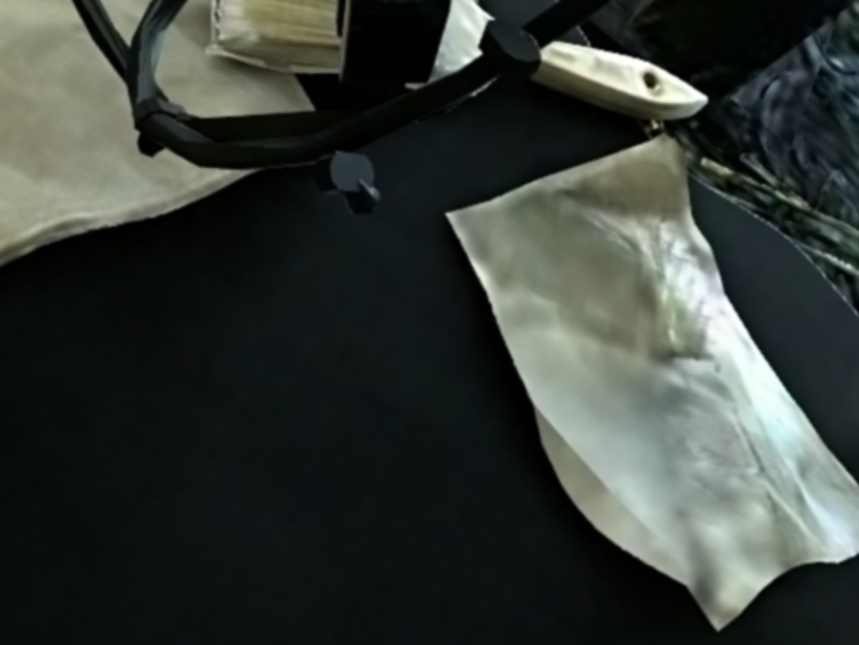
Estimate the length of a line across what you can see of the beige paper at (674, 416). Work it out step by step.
True span ≈ 15.3 cm
Opposite edges: (547, 176), (764, 586)
Span in pixels = √((764 − 547)² + (586 − 176)²) = 464 px
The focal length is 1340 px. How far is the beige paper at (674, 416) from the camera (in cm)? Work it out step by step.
Distance from the camera = focal length × true span ÷ span in pixels = 1340 × 15.3 ÷ 464 = 44.2 cm
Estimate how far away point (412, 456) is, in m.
0.398
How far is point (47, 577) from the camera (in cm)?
32.7
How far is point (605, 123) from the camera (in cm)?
51.6
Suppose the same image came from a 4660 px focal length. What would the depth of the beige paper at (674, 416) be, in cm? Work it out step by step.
Distance from the camera = focal length × true span ÷ span in pixels = 4660 × 15.3 ÷ 464 = 153.7 cm
